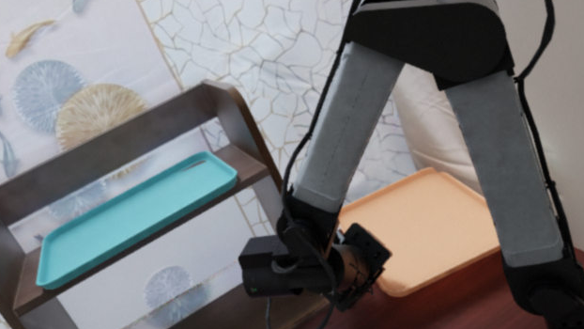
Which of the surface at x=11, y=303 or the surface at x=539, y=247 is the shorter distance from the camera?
The surface at x=539, y=247.
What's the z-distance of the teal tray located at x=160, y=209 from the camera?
75.7 cm.
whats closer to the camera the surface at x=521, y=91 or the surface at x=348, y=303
The surface at x=521, y=91.
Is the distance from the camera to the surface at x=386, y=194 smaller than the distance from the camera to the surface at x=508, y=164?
Nope.
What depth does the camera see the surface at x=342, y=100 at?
48.1 cm.
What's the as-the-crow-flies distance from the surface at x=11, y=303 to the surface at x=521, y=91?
64.2 cm.
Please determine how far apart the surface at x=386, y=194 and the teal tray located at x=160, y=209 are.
41.7 cm.
